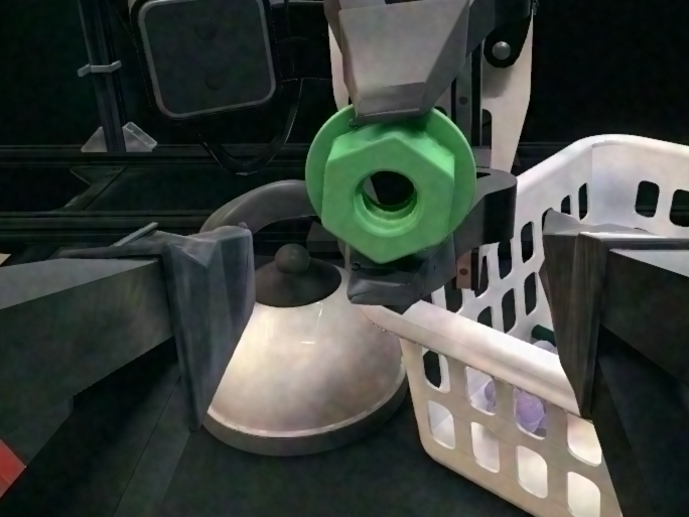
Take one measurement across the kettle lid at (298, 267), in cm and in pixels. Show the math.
Actual size: about 3.5 cm
Opposite edges: (298, 245), (298, 306)
Size in pixels = 306 - 245 = 61 px
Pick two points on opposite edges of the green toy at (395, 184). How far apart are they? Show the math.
Actual size: about 3.4 cm
Opposite edges: (306, 180), (475, 189)
Size in pixels = sqrt((475 - 306)^2 + (189 - 180)^2) = 169 px
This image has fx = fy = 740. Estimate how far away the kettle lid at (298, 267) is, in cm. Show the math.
Depth = focal length * actual size / size in pixels = 740 * 3.5 / 61 = 42.5 cm
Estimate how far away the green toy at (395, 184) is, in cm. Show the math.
Depth = focal length * actual size / size in pixels = 740 * 3.4 / 169 = 14.9 cm
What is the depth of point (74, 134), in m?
0.804
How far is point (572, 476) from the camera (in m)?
0.370
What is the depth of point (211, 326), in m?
0.093
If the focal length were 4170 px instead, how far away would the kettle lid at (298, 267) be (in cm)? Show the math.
Depth = focal length * actual size / size in pixels = 4170 * 3.5 / 61 = 239.3 cm
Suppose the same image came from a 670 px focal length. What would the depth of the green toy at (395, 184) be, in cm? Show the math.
Depth = focal length * actual size / size in pixels = 670 * 3.4 / 169 = 13.5 cm
